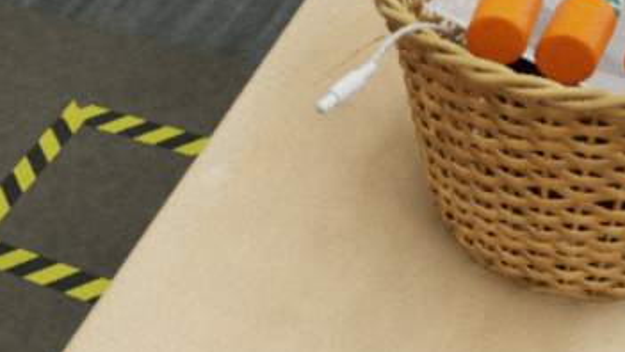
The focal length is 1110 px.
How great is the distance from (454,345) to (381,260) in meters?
0.049

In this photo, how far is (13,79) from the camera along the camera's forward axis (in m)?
2.081

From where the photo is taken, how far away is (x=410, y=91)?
0.424 meters

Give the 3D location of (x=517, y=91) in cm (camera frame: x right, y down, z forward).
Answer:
(6.0, -2.5, 33.8)

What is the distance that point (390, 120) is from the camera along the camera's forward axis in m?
0.500

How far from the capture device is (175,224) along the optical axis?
461 mm

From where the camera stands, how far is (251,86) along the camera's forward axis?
1.709ft

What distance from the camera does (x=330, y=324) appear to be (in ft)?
1.384

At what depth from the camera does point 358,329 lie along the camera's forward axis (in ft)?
1.377

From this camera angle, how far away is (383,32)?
0.544 meters

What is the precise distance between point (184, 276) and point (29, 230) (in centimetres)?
141.9

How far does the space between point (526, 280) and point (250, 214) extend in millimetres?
114

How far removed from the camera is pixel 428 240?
0.449 metres

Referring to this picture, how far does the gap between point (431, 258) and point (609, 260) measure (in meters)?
0.072

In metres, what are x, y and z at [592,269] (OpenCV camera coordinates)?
(0.098, 0.033, 0.404)

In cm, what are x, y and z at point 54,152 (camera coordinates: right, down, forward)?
(-45.7, -4.4, 192.8)

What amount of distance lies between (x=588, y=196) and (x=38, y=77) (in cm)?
182.6

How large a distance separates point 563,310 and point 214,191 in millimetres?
151
